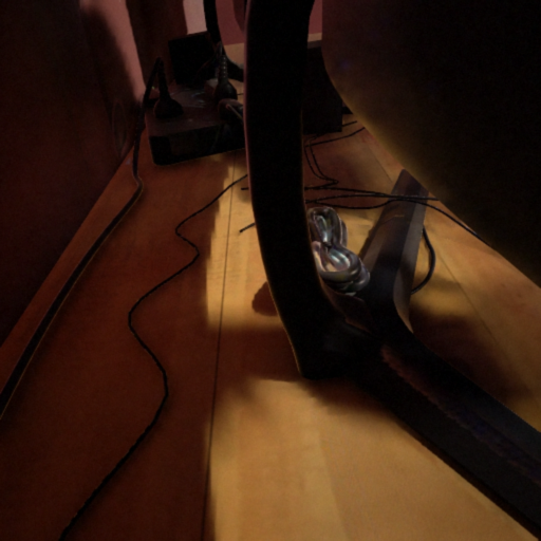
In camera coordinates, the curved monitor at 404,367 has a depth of 24.1 cm.
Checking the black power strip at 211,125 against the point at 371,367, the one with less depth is the point at 371,367.
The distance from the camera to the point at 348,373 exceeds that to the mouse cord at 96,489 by 4.0 cm.
